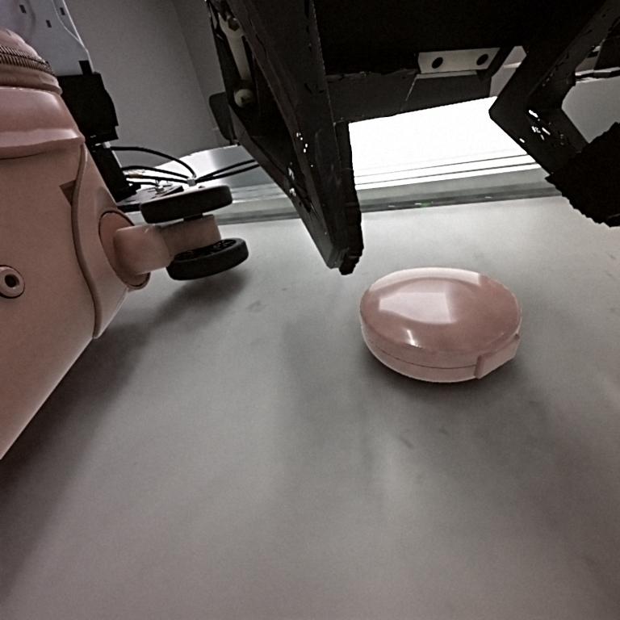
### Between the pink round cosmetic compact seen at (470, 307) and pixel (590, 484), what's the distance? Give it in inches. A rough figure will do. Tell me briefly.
~2 inches

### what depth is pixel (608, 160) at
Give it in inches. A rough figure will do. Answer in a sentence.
The depth is 3 inches.

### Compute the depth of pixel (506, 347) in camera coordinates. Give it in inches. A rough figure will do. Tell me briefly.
About 4 inches from the camera.

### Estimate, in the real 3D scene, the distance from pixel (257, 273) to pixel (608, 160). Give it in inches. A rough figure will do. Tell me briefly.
Close to 7 inches.

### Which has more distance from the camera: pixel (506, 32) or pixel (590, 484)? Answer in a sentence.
It would be pixel (506, 32).

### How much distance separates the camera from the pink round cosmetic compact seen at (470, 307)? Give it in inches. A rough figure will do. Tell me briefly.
Roughly 4 inches.

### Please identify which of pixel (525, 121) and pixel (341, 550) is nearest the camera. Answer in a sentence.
Pixel (341, 550) is nearer the lens.

